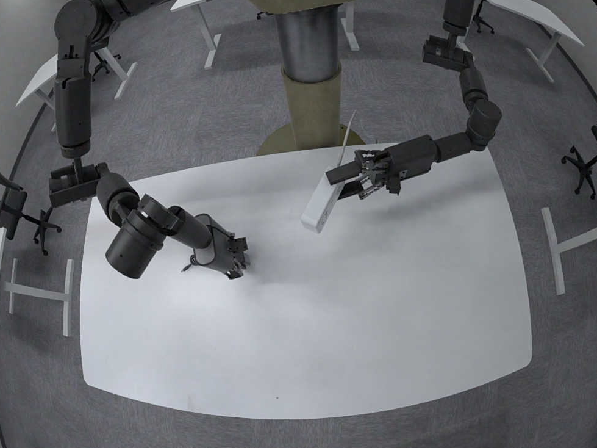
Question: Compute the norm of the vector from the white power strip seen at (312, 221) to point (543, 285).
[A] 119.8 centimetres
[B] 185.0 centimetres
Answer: B

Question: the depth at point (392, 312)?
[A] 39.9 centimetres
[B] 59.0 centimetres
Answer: B

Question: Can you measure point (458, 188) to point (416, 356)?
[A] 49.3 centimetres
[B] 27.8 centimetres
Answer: A

